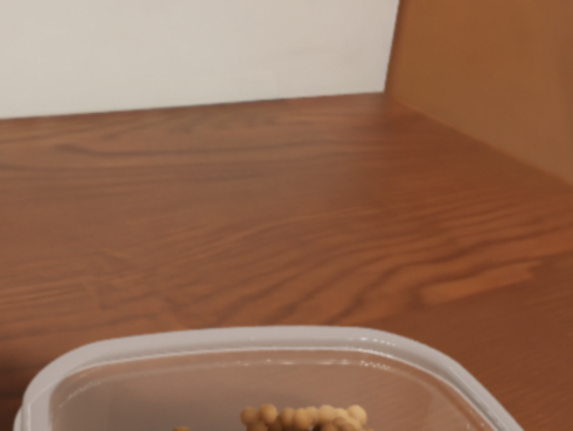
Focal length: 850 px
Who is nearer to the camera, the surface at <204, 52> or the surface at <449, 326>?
the surface at <449, 326>

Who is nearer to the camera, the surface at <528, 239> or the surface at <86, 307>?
the surface at <86, 307>

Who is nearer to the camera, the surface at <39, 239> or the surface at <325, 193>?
the surface at <39, 239>

